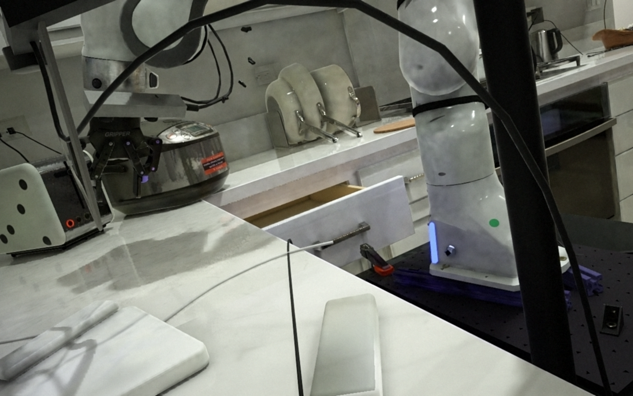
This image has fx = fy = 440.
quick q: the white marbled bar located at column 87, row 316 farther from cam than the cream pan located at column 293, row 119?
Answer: no
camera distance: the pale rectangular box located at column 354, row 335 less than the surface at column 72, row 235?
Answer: yes
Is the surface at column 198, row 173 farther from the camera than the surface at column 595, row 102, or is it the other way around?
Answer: the surface at column 595, row 102
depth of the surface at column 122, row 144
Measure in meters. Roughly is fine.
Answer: about 0.70 m
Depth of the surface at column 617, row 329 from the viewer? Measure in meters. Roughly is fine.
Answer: about 0.51 m
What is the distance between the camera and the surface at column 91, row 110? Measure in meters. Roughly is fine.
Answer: about 0.30 m
